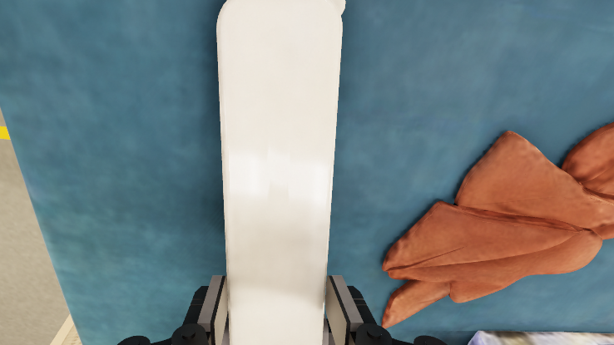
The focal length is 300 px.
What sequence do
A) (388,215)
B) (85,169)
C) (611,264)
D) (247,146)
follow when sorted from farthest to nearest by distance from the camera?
(611,264)
(388,215)
(85,169)
(247,146)

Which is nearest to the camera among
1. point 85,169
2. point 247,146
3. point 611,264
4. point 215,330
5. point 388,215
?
point 215,330

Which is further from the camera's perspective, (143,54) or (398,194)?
(398,194)

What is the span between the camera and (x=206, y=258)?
0.205m

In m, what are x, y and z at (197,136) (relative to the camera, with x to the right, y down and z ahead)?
(-0.064, -0.020, 0.164)

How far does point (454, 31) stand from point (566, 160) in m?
0.107

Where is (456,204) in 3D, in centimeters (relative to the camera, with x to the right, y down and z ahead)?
(9.3, 2.2, 21.0)

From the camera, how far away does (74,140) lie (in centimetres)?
15.5

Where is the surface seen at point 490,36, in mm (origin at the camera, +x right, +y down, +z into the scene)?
(85, -65, 164)

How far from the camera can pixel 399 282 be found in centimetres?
23.8

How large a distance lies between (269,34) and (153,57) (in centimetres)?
6.5

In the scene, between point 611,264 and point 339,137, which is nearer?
point 339,137

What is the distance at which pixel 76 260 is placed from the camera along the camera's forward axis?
0.192 m

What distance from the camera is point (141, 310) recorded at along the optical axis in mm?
222

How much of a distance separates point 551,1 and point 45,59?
241 millimetres

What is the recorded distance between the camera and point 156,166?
6.65 inches

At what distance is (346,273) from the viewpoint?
228mm

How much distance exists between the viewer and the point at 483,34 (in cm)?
16.3

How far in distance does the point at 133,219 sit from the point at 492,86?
0.223 meters

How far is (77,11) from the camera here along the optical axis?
13.0cm

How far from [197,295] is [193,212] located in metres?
0.069

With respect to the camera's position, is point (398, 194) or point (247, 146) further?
point (398, 194)

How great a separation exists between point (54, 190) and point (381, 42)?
0.676ft
